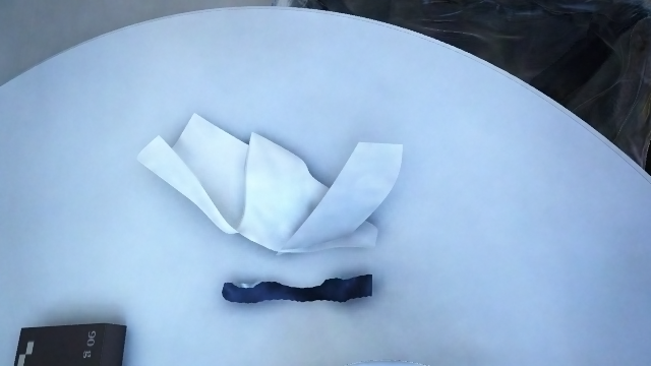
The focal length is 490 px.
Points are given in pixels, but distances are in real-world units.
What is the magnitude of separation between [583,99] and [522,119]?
21.89 inches

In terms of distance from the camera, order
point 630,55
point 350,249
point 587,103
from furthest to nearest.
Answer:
1. point 587,103
2. point 630,55
3. point 350,249

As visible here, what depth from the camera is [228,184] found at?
0.32 metres

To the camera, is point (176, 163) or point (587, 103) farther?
point (587, 103)

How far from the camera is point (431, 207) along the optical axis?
288 millimetres

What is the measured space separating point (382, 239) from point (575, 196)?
0.11 meters

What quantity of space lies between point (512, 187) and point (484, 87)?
0.219ft

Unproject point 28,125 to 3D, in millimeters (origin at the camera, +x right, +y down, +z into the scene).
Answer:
(-247, -48, 413)

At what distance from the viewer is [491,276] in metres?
0.27

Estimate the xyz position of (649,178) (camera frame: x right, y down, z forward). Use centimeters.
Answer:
(17.0, -0.2, 26.0)

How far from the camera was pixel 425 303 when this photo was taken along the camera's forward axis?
0.886 feet

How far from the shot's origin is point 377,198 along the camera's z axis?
0.868 ft

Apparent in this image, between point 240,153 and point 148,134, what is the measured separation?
8.9 centimetres

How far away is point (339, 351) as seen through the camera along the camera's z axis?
10.80 inches

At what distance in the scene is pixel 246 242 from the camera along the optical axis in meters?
0.32

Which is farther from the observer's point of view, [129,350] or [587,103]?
[587,103]

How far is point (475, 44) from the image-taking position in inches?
30.61

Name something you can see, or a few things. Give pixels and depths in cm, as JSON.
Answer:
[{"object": "small dark blue strip", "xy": [238, 291], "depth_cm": 29.5}, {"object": "crumpled white sheet", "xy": [230, 189], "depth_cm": 31.8}]
